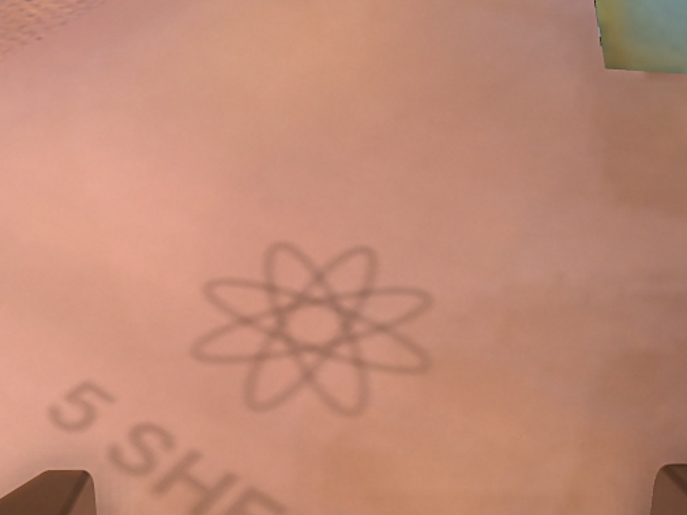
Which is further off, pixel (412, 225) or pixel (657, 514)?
pixel (412, 225)
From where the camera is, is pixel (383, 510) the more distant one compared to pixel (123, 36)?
No.
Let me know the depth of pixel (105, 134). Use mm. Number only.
165
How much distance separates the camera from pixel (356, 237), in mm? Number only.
151
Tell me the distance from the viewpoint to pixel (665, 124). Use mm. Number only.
168
